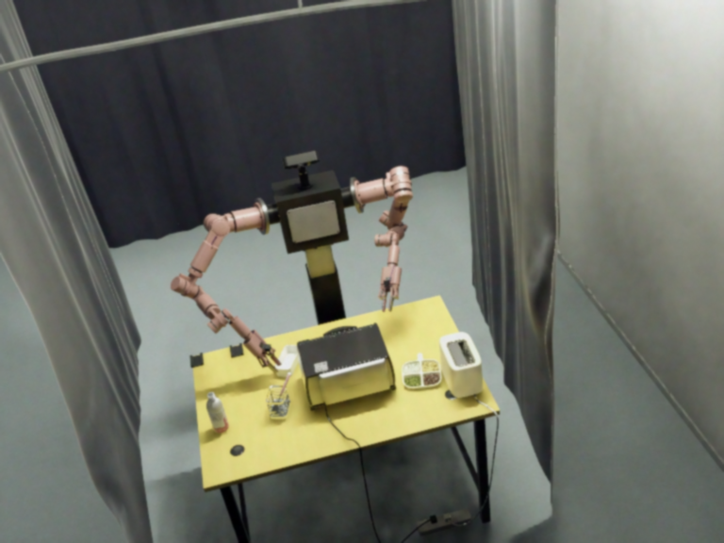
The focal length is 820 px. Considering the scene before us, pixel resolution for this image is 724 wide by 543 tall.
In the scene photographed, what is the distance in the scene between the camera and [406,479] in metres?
3.975

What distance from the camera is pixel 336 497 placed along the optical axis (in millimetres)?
3942

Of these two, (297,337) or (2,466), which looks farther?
(2,466)

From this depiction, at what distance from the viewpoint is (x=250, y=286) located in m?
5.441

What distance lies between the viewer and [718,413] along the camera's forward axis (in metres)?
3.708

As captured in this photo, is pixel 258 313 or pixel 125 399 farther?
pixel 258 313

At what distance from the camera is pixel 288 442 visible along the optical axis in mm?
3265

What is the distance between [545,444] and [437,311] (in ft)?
2.570

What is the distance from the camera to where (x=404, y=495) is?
389.9 cm

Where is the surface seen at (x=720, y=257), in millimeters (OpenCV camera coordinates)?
(1485, -57, 3389)

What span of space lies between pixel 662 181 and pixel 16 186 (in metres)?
2.733

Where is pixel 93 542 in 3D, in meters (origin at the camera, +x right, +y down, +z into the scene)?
(-1.281, 1.294, 3.908)

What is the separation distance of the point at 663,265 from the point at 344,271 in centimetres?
218.2

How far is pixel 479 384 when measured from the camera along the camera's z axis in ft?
10.851

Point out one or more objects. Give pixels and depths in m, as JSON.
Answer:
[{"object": "cream toaster", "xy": [468, 380], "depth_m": 3.281}, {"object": "black toaster oven", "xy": [336, 375], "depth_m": 3.272}, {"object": "wire utensil basket", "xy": [285, 403], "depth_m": 3.429}, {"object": "white divided snack tray", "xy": [422, 373], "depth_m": 3.459}]

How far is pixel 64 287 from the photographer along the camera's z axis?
3.372m

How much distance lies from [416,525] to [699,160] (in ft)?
6.628
